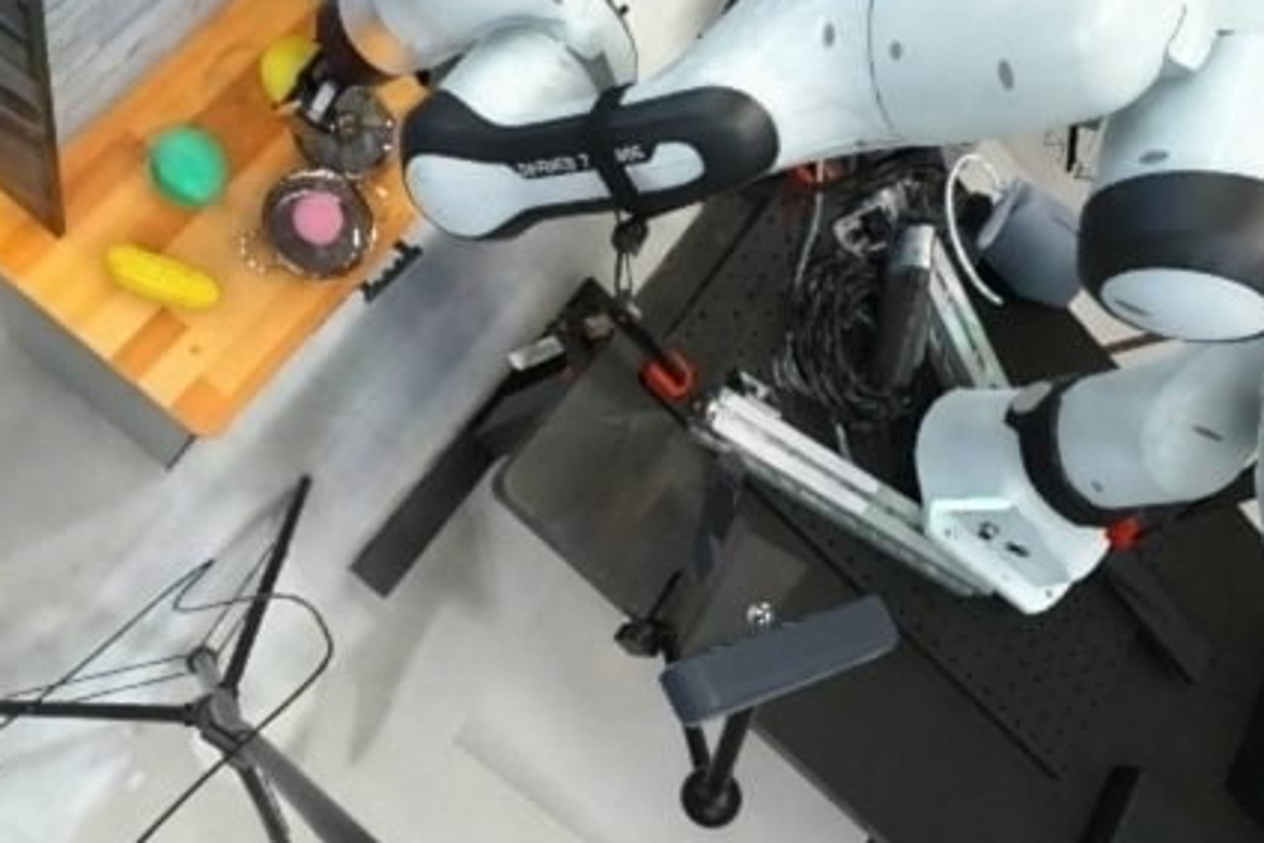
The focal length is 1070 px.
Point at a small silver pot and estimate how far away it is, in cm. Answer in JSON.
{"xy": [350, 198], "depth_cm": 96.2}
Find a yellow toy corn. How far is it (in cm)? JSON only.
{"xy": [147, 275], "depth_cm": 87.0}
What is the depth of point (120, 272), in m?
0.86
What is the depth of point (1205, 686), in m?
1.19
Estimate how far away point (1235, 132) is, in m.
0.44
